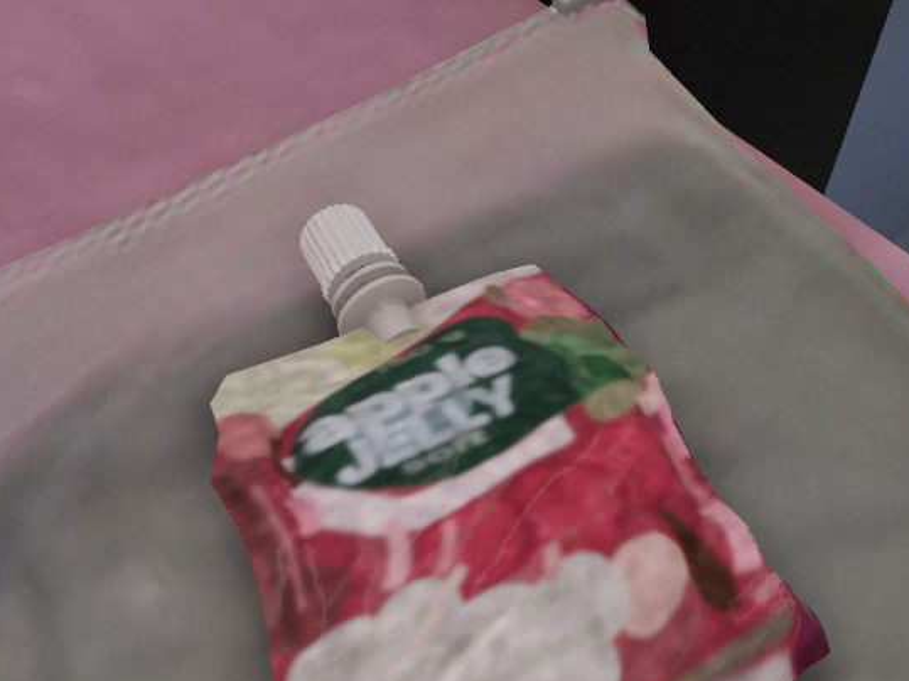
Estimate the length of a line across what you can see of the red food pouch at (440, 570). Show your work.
True size ≈ 8.5 cm
Edge pixels: (270, 647), (694, 458)
Apparent size = √((694 − 270)² + (647 − 458)²) = 464 px
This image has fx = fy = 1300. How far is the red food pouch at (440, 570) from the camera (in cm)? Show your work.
Distance from the camera = focal length × true size / apparent size = 1300 × 8.5 / 464 = 23.8 cm
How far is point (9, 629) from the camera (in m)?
0.249
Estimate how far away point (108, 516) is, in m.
0.261
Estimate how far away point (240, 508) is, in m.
0.237
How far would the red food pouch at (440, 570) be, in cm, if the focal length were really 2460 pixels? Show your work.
Distance from the camera = focal length × true size / apparent size = 2460 × 8.5 / 464 = 45.1 cm
